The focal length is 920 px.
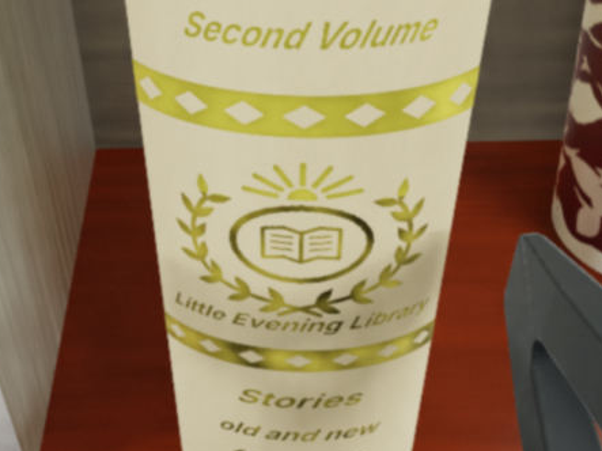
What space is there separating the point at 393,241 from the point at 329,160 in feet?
0.064

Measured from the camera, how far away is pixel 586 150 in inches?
10.63

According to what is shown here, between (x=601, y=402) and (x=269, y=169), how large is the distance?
0.052 m

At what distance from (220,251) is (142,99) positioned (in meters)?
0.026

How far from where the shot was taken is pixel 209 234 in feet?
0.447

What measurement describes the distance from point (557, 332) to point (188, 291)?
0.201 feet

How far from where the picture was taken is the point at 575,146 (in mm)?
276

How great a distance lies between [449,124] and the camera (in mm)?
125

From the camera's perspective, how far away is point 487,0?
0.115 m

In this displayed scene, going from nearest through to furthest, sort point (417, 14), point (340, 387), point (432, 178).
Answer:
point (417, 14), point (432, 178), point (340, 387)

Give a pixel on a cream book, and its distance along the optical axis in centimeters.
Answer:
(330, 250), 13.5 centimeters

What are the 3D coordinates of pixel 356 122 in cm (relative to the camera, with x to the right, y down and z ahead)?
(0.7, -1.3, 12.0)

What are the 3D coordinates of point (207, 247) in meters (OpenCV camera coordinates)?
(-0.014, 0.003, 0.138)

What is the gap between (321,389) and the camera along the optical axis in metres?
0.158

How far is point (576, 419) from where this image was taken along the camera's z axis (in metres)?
0.119

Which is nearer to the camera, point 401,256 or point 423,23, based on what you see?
point 423,23

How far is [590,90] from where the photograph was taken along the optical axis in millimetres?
259

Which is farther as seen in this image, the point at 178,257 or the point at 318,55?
the point at 178,257
